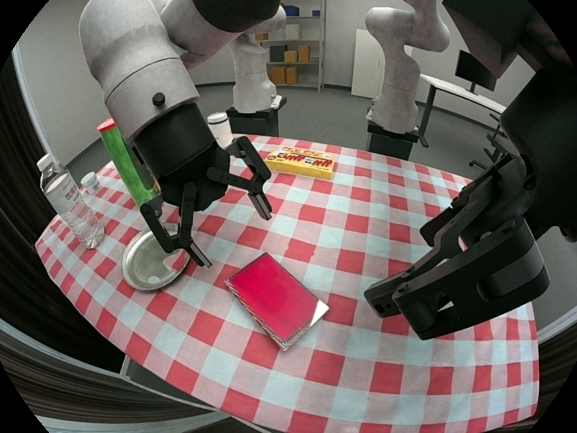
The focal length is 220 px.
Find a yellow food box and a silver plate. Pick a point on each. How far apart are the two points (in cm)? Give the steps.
Yellow food box: at (290, 155), depth ≈ 48.6 cm
Silver plate: at (137, 268), depth ≈ 30.9 cm
Offset in the image plane ≈ 34.2 cm
Depth offset = 48.6 − 30.9 = 17.7 cm
Total distance = √(offset in the image plane² + depth offset²) = √(34.2² + 17.7²) = 38.5 cm
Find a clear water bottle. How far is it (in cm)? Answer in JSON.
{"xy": [59, 186], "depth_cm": 22.7}
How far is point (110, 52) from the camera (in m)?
0.107
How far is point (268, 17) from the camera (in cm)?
15.4
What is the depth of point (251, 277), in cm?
29.3
